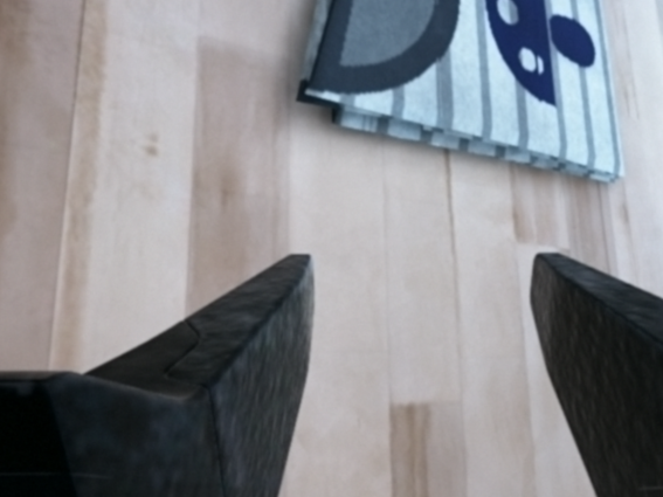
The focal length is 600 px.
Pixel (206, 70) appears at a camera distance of 248 mm.
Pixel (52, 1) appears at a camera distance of 223 mm.
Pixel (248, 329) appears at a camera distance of 73 mm.
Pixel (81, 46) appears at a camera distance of 225 mm.
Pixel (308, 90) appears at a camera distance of 247 mm.
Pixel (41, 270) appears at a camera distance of 206 mm.
